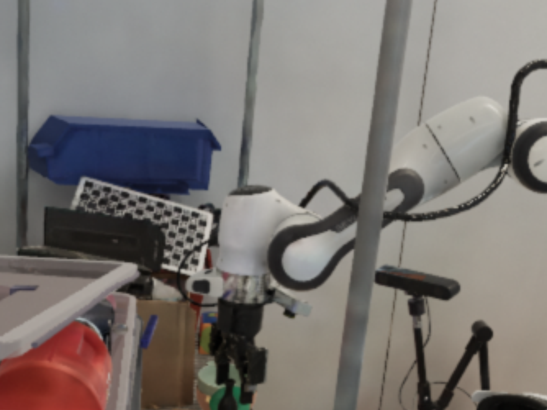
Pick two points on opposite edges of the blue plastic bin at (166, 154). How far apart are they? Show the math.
Real span ≈ 15.4 cm
Opposite edges: (123, 186), (125, 118)
Span in the image = √((125 − 123)² + (186 − 118)²) = 68 px
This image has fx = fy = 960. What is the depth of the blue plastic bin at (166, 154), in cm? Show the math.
Depth = focal length × real span ÷ span in the image = 960 × 15.4 ÷ 68 = 217.4 cm
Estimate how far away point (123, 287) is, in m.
1.875
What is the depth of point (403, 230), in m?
2.436
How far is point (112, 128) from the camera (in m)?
2.103
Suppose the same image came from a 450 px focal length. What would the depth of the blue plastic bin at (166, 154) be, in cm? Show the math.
Depth = focal length × real span ÷ span in the image = 450 × 15.4 ÷ 68 = 101.9 cm
